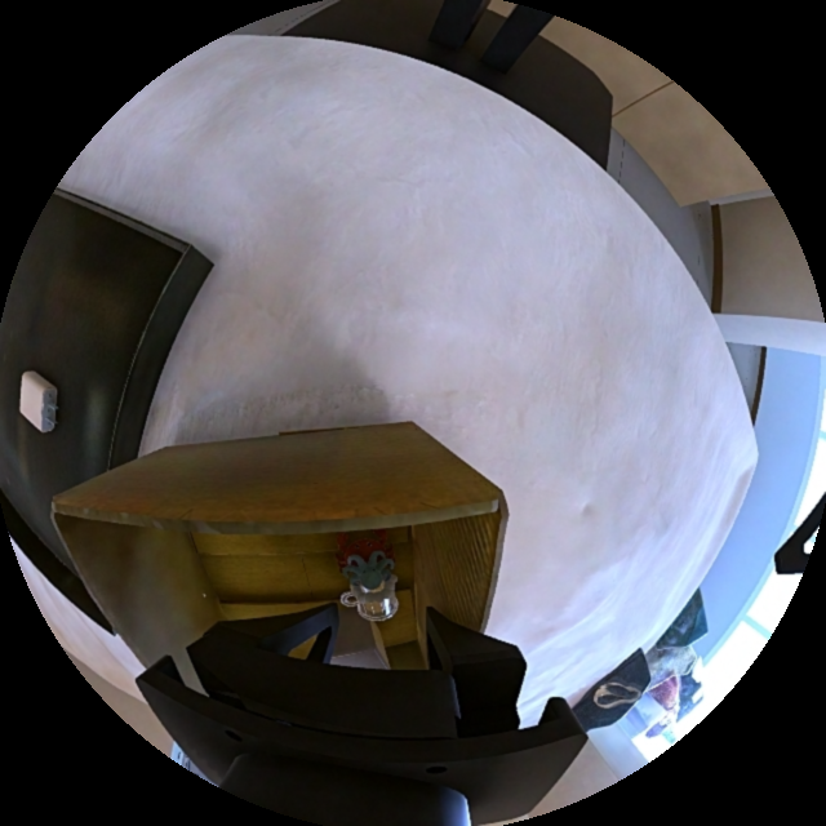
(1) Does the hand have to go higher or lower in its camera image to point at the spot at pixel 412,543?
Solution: up
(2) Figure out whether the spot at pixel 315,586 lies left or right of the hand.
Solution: left
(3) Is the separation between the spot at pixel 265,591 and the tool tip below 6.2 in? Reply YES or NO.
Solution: YES
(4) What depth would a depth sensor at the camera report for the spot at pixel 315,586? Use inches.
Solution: 6 in
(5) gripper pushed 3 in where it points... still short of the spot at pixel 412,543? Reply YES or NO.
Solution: NO
